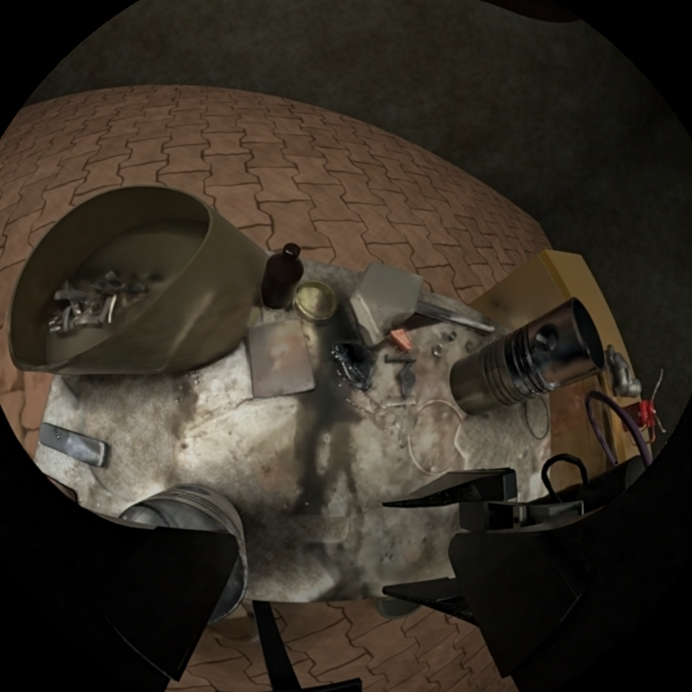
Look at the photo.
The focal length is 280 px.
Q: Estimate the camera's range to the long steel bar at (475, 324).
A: approx. 50.0 centimetres
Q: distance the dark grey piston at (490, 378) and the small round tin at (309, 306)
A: approx. 28.1 centimetres
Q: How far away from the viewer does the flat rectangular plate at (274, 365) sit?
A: approx. 33.7 centimetres
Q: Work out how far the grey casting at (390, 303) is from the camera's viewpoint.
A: approx. 39.9 centimetres
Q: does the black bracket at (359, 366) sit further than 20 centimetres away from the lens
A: yes
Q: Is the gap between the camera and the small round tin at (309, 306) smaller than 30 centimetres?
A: no
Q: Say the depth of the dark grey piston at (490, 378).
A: approx. 36.4 centimetres
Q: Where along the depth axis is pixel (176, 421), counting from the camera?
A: approx. 27.2 centimetres
